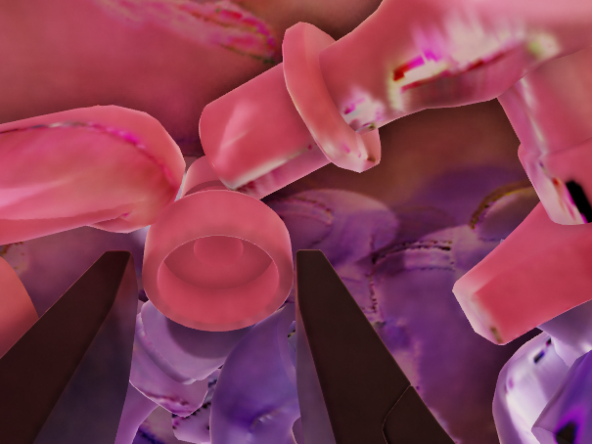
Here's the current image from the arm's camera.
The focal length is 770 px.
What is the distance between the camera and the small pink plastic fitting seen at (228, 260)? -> 13.4 centimetres.
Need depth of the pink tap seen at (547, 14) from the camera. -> 10.2 centimetres.
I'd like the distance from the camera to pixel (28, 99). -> 13.6 centimetres.
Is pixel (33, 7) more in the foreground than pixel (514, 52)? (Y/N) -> N.
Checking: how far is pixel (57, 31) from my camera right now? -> 13.0 centimetres.
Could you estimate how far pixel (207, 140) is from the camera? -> 12.4 centimetres.
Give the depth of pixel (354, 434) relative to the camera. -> 8.5 centimetres.
